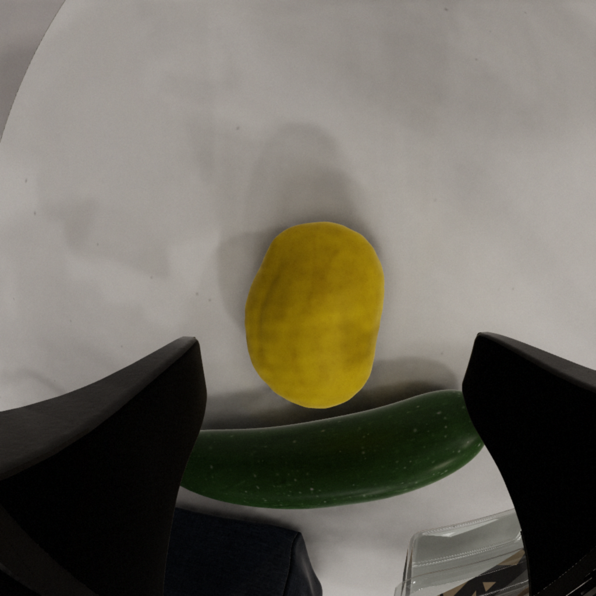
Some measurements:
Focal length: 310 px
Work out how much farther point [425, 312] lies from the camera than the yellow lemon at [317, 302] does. 1.7 inches
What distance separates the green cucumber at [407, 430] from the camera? 4.2 inches
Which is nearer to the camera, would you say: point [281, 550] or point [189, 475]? Point [189, 475]
